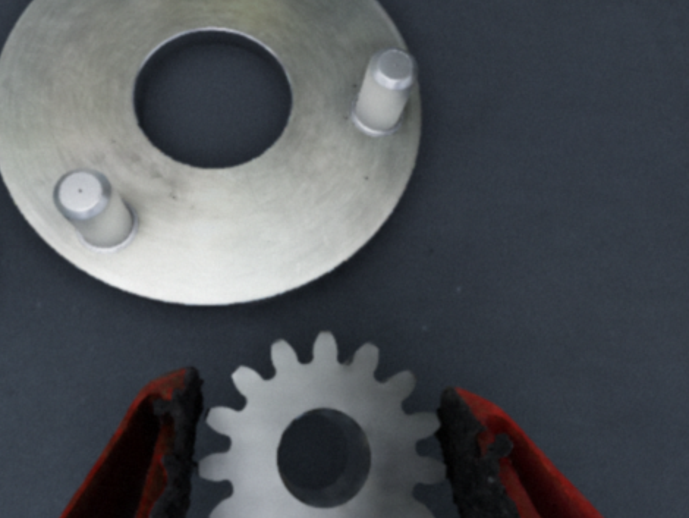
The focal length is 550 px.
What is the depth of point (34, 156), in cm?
16.7
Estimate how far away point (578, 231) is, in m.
0.185
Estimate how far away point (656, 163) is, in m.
0.194
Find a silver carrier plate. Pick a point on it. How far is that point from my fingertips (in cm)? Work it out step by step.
Where the fingertips would meet: pixel (320, 408), depth ≈ 10.2 cm
Silver carrier plate: pixel (150, 219), depth ≈ 16.5 cm
Forward = object depth - fingertip depth = 16.5 - 10.2 = 6.3 cm
Right of the fingertips ≈ -5.0 cm
Down from the fingertips ≈ -4.0 cm
Total distance = sqrt(forward^2 + right^2 + down^2) = sqrt(6.3^2 + (-5.0)^2 + (-4.0)^2) = 9.0 cm
